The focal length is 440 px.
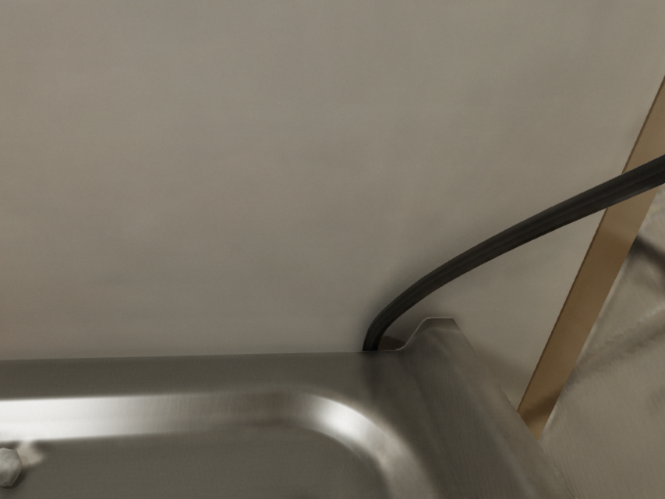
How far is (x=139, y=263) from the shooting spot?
0.171 meters

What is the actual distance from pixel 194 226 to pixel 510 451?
0.436 feet

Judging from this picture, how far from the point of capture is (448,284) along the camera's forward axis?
0.203 metres

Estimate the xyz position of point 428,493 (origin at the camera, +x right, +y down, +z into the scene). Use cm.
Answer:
(3.0, 7.8, 14.0)

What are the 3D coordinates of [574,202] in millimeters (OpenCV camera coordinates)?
(71, -14, 131)

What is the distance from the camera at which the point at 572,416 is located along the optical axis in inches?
8.15

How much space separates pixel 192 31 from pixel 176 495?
14.6 centimetres

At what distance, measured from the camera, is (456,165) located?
175 mm

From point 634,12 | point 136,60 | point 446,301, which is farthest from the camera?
point 446,301

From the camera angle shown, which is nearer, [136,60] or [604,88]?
[136,60]

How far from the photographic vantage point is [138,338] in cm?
18.8

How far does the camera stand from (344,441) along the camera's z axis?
0.530 ft

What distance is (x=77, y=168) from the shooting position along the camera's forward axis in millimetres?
150

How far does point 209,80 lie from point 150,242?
0.213 feet

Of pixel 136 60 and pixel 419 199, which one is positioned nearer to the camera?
pixel 136 60

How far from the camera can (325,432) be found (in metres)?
0.164

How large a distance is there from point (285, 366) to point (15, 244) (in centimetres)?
11.3
